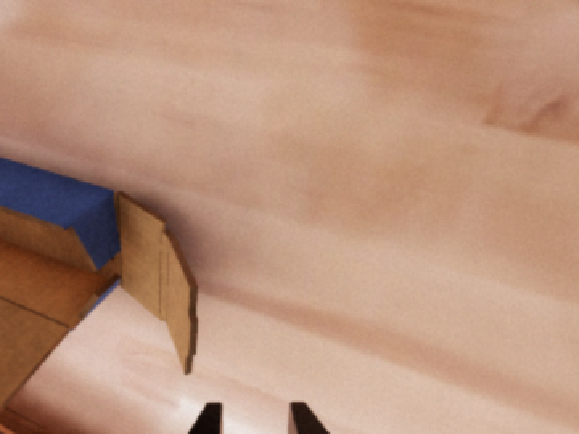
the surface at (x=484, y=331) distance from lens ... 13 cm
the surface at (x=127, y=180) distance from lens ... 14 cm
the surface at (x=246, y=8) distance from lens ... 10 cm
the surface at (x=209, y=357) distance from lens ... 17 cm
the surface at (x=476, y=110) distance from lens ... 10 cm
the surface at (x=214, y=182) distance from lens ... 13 cm
